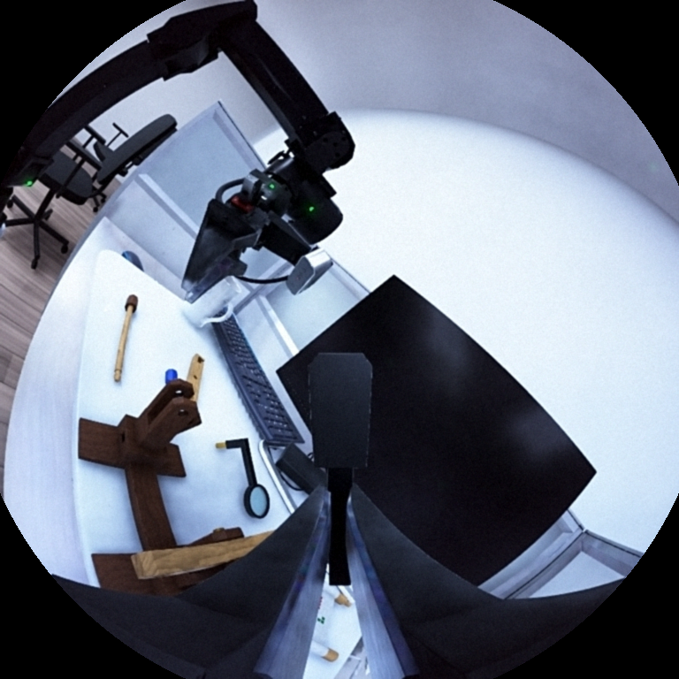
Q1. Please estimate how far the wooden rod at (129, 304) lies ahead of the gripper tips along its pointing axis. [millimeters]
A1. ~237 millimeters

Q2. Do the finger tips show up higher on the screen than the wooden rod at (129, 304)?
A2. No

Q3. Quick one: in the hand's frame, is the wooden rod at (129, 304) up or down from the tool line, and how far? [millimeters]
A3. 82 millimeters up

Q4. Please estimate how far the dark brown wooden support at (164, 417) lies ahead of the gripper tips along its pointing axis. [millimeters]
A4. ~84 millimeters

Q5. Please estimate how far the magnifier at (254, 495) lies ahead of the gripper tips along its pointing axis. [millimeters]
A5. ~182 millimeters

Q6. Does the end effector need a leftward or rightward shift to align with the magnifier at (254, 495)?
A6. Left

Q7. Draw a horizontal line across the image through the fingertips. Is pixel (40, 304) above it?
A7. Yes

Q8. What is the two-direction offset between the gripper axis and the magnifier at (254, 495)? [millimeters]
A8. 109 millimeters to the left, 166 millimeters down

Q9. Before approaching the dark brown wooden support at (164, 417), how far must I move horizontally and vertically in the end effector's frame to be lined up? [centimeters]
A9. 13.5 centimeters to the left, 1.7 centimeters down

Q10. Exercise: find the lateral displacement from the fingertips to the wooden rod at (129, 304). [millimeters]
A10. 325 millimeters to the left

